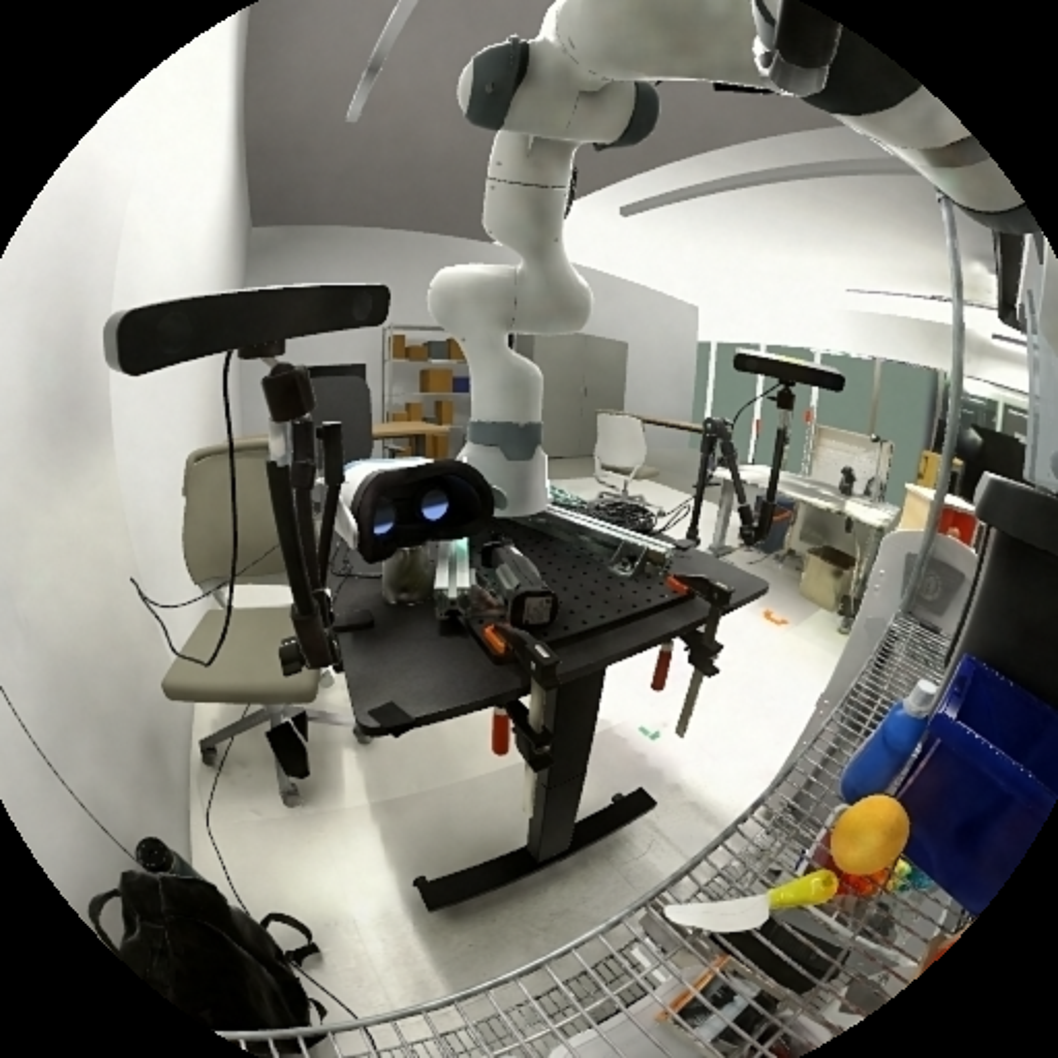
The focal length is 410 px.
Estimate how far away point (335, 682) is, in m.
1.34
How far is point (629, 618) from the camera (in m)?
0.46
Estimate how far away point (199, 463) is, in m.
0.97
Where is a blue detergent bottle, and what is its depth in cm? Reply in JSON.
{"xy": [877, 757], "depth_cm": 20.6}
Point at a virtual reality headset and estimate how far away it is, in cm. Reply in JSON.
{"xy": [379, 525], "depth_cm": 44.0}
